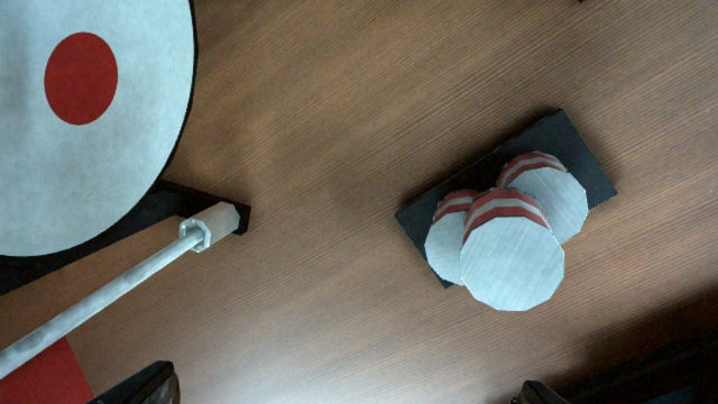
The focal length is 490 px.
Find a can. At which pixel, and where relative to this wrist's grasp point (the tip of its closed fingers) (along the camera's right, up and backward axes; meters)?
(497, 249), offset (0.059, 0.018, -0.107)

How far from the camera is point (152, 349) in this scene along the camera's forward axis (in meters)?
0.414

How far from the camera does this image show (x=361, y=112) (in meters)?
0.322

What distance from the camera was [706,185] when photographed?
0.286m

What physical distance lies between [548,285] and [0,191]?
0.221m

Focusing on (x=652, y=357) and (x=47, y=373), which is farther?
(x=652, y=357)

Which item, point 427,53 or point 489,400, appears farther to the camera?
point 489,400

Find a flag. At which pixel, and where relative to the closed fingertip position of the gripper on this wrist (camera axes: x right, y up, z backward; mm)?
(35, 373), offset (-129, -32, -104)

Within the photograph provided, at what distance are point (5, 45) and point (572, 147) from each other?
27.6 cm

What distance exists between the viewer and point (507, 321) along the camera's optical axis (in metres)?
0.335

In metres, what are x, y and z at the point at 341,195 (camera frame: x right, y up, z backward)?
(-0.012, 0.004, -0.340)

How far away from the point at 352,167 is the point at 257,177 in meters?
0.071

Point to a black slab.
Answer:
[552,131]

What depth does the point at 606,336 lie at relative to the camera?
12.67 inches

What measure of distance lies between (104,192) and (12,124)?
65mm

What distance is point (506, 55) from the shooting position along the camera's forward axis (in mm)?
294

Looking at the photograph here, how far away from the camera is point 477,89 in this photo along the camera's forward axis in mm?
302

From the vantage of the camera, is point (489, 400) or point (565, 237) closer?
point (565, 237)

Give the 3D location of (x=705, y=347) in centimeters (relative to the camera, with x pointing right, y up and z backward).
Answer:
(20.6, -8.7, -29.4)

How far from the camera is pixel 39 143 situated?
0.204 metres
